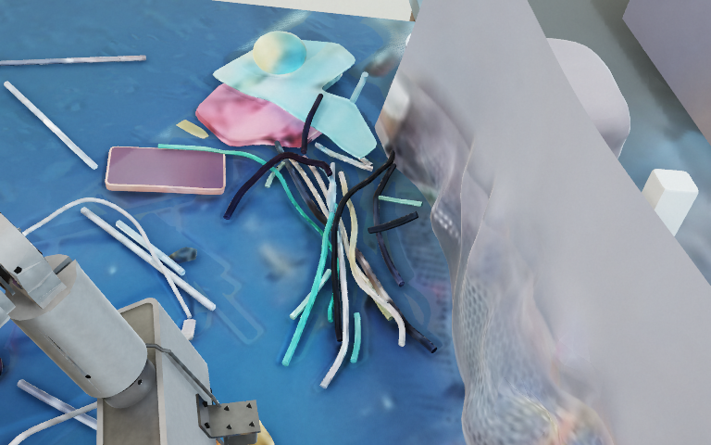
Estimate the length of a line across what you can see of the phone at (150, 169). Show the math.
Physical size ≈ 13.3 cm
Edges: (106, 168), (224, 173)
Size in pixels = sqrt((224 - 106)^2 + (173 - 168)^2) = 118 px
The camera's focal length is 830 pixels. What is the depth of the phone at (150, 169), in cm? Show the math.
Depth = focal length * physical size / size in pixels = 830 * 13.3 / 118 = 93.6 cm
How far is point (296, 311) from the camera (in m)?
0.827
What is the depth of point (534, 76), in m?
0.679
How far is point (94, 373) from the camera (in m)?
0.491
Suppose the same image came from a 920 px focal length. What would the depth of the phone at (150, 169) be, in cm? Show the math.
Depth = focal length * physical size / size in pixels = 920 * 13.3 / 118 = 103.7 cm
